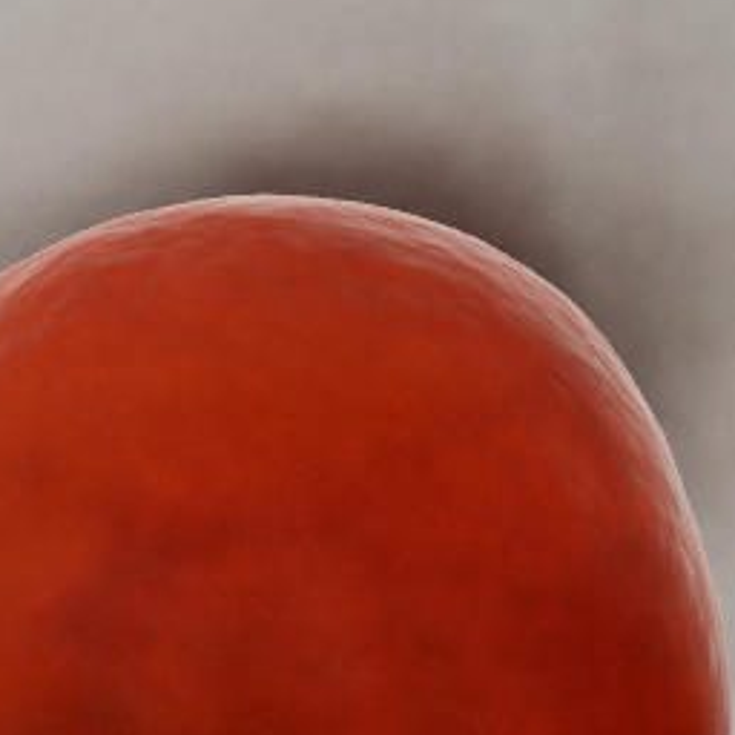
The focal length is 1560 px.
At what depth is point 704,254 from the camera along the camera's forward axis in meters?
0.147

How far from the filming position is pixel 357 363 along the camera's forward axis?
0.098 m

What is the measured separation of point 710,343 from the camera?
0.150 m

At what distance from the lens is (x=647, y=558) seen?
10.3cm

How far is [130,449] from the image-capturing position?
0.095 meters

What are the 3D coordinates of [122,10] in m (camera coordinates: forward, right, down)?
(0.134, -0.021, -0.031)

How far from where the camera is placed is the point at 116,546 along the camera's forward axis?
0.093 m

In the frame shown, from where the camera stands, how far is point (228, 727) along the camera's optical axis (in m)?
0.093

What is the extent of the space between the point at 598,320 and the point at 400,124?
1.06 inches

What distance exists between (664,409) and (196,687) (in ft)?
0.238

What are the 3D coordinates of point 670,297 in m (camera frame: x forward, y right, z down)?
(0.148, 0.028, -0.007)

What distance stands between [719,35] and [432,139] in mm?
27

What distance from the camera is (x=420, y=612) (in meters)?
0.093

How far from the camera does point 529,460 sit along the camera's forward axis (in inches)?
3.92

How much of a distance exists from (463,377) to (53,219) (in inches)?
2.14

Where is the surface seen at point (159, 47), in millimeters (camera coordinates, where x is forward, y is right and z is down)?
(135, -18, -28)
